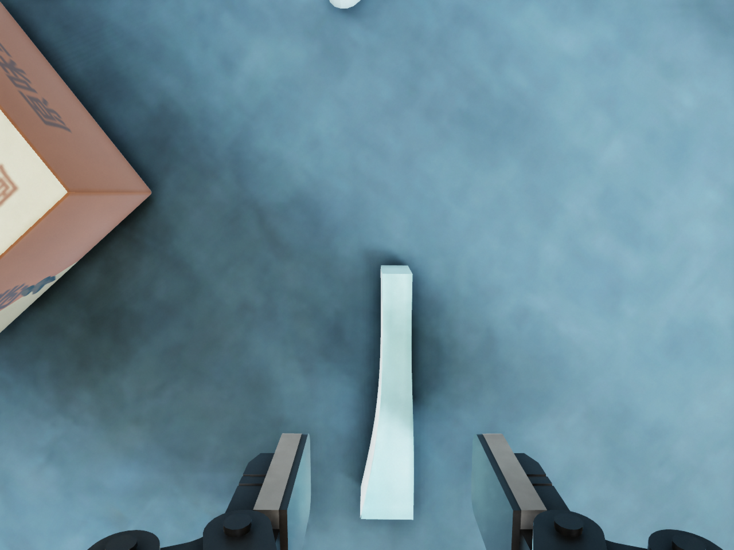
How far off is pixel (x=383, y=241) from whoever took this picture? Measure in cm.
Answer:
17.7 cm
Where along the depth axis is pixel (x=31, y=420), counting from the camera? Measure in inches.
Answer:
7.3 in
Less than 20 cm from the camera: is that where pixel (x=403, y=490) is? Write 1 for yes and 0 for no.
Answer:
1
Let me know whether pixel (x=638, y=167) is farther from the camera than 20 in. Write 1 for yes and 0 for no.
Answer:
0
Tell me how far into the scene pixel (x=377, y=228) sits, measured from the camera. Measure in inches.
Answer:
7.0 in
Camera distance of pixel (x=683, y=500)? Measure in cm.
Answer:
19.0 cm
